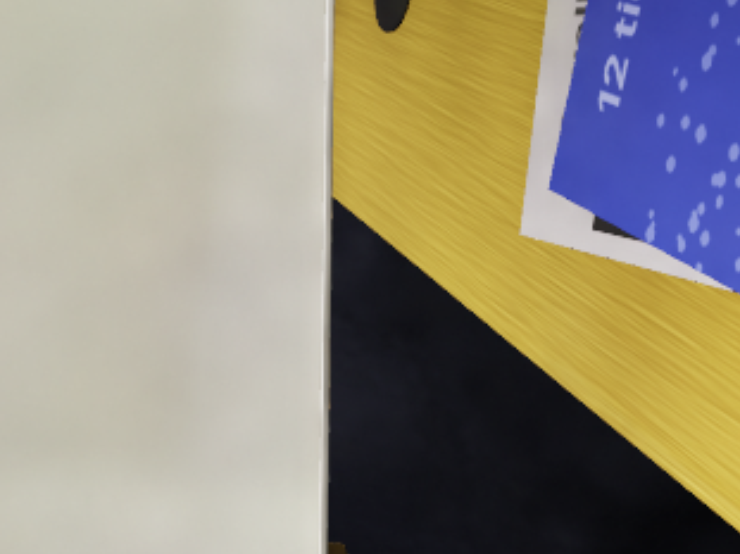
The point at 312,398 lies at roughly 125 mm from the camera.
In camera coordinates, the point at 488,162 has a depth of 833 mm.
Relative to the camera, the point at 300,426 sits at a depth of 125 mm.
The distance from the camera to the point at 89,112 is 123 mm.
